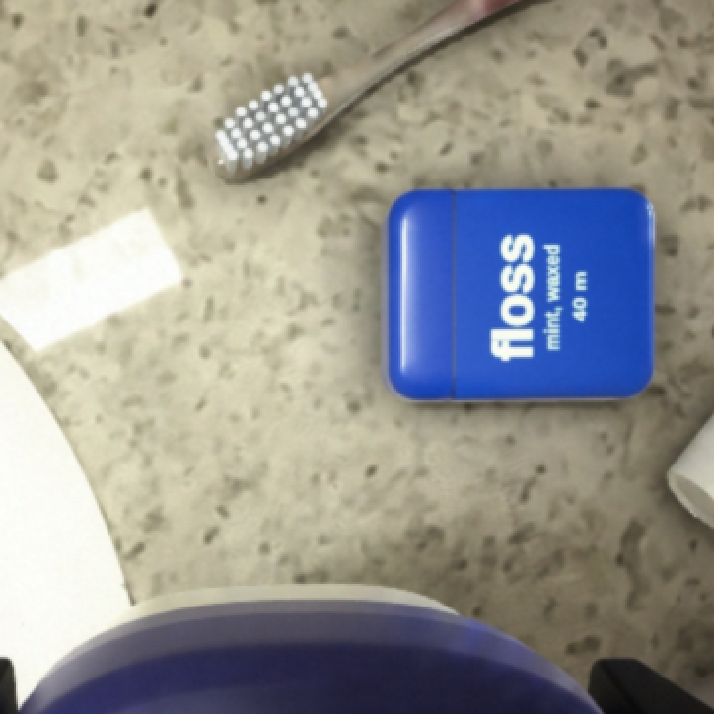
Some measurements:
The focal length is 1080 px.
Pointing the fingers straight at the toothbrush seen at <296, 111> calls for a shift of 0.3 inches right and 1.8 inches up.
Right now, the blue floss box seen at <472, 285> is 4.6 inches from the gripper tips.
The fingertips would draw level with the toothbrush seen at <296, 111> after a forward move of 4.8 inches.
